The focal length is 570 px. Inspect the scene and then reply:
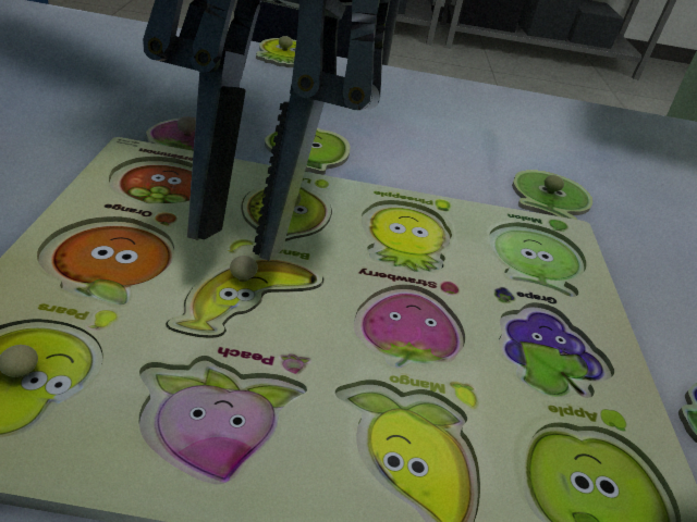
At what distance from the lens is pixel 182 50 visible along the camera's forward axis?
8.59 inches

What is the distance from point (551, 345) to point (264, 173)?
0.189 metres

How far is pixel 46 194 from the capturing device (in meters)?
0.307

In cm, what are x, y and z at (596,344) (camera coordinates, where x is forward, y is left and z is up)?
(26.9, -11.7, -3.9)

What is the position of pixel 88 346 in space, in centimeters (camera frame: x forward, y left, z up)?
(22.5, 10.3, -3.4)

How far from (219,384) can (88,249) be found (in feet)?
0.340

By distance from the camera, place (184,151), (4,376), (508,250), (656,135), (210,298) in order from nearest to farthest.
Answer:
(4,376) < (210,298) < (508,250) < (184,151) < (656,135)

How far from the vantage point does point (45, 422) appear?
0.644 ft

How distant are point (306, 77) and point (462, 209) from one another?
0.531 feet

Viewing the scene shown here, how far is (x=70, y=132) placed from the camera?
36.0 cm

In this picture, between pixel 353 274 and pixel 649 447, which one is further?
pixel 353 274

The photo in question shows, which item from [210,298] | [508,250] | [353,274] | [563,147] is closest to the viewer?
[210,298]

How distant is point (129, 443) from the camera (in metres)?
0.195

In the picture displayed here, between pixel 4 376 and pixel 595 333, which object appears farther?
pixel 595 333

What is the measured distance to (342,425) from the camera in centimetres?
21.4

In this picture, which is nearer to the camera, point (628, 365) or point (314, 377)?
point (314, 377)

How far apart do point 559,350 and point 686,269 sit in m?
0.130

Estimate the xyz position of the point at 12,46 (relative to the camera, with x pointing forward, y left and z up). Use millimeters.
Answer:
(447, 263, 169)

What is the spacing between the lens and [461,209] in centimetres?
34.3

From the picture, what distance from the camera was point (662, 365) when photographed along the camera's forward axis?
27.2 centimetres

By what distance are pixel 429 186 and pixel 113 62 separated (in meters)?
0.273

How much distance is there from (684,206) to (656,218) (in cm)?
3.7

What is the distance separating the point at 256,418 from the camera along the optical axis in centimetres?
21.5
